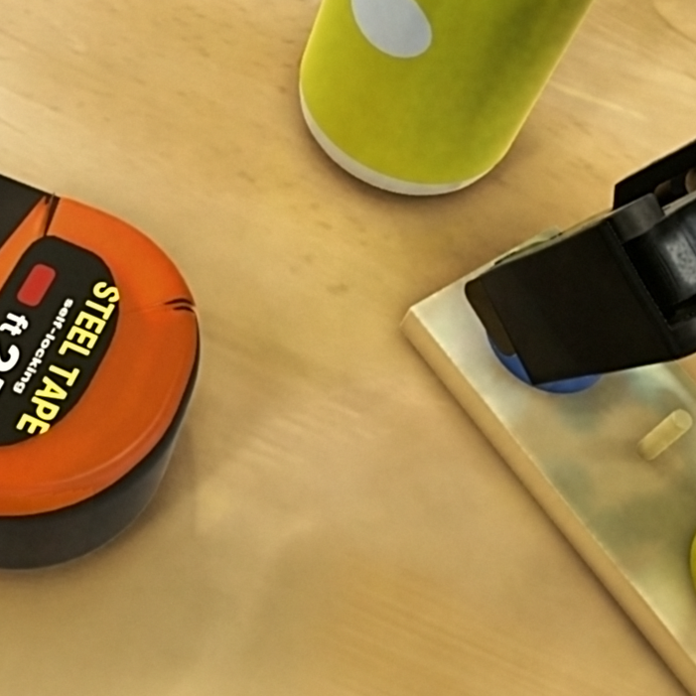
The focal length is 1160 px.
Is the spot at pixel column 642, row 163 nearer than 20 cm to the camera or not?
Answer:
Nope
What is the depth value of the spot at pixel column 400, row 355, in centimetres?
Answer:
32.2 cm
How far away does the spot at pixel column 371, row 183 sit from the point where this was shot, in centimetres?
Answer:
34.3 cm
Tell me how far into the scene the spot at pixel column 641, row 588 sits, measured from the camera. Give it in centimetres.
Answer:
29.5 cm
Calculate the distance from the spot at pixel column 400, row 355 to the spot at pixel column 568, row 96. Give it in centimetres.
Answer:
12.5 cm
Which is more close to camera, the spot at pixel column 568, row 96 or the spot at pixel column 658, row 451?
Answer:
The spot at pixel column 658, row 451
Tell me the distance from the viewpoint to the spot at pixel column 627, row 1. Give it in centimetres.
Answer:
42.0 cm
